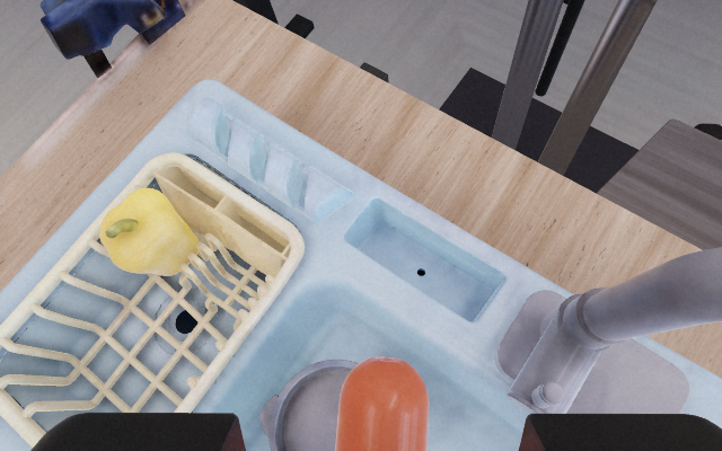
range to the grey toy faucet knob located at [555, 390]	176 millimetres
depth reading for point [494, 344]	265 millimetres
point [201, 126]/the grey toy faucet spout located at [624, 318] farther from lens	Point [201, 126]
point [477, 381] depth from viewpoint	272 millimetres
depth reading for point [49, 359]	332 millimetres
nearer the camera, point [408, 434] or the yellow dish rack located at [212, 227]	Point [408, 434]
